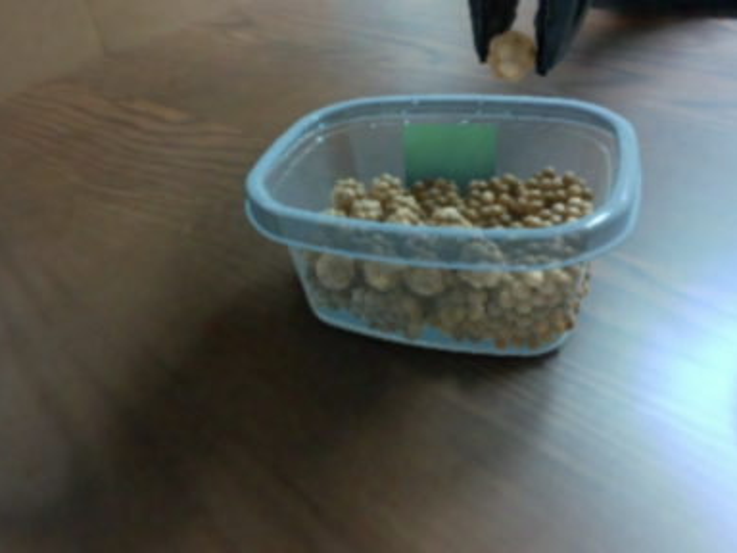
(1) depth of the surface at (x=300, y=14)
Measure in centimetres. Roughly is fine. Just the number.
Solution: 75
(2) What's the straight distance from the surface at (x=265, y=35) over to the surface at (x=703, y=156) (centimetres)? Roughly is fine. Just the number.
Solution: 51
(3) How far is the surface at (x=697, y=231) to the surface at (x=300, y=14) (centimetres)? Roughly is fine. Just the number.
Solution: 59
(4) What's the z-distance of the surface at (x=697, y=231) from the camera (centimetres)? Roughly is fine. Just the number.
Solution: 31
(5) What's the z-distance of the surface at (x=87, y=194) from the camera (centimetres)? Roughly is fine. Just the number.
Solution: 44
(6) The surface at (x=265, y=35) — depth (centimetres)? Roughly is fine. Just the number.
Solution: 69
